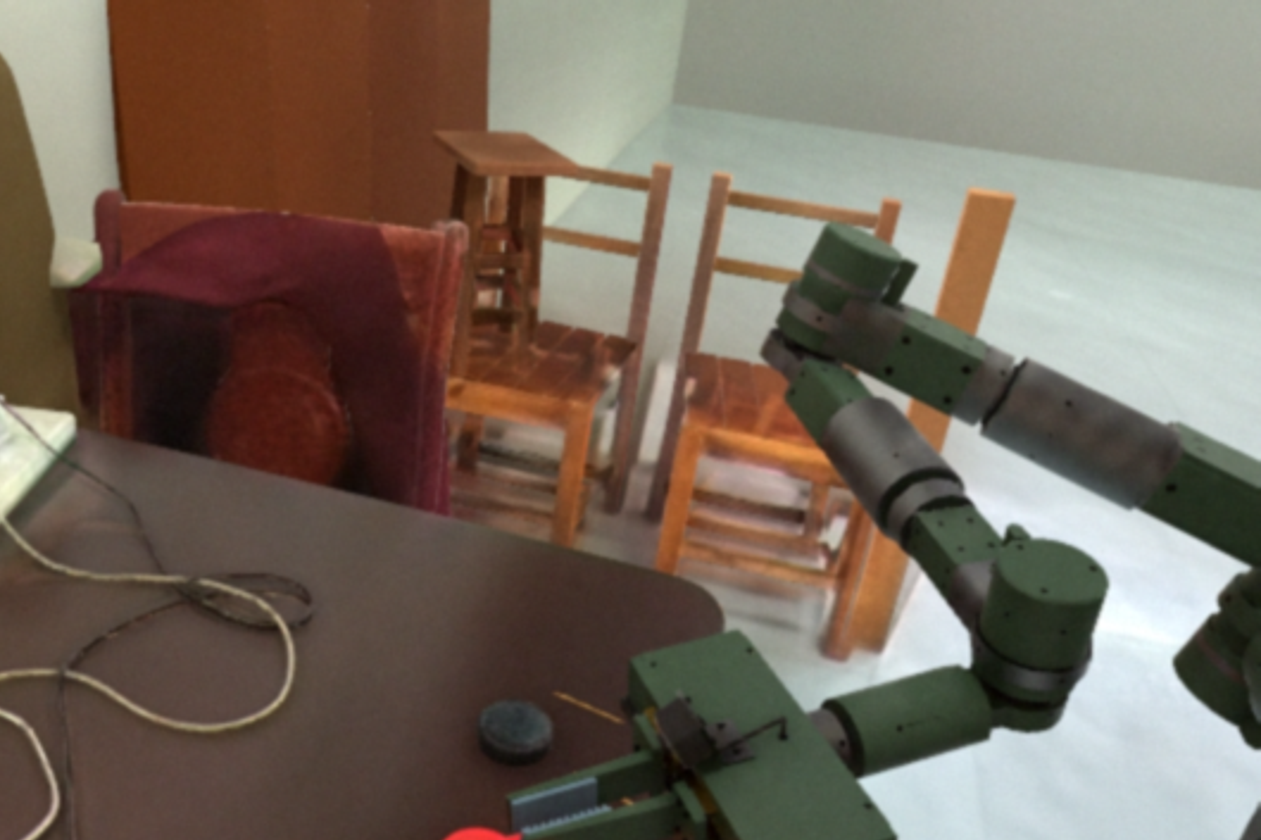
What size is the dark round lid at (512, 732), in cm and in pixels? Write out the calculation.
Real size ≈ 5.1 cm
Edges: (475, 732), (551, 732)
Size in the image = 551 − 475 = 76 px
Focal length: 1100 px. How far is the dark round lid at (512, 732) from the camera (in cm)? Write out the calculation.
Depth = focal length × real size ÷ size in the image = 1100 × 5.1 ÷ 76 = 73.8 cm
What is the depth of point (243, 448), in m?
1.318
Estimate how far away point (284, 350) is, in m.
1.279
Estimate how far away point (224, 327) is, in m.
1.352
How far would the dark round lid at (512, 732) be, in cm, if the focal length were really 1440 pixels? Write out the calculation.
Depth = focal length × real size ÷ size in the image = 1440 × 5.1 ÷ 76 = 96.6 cm
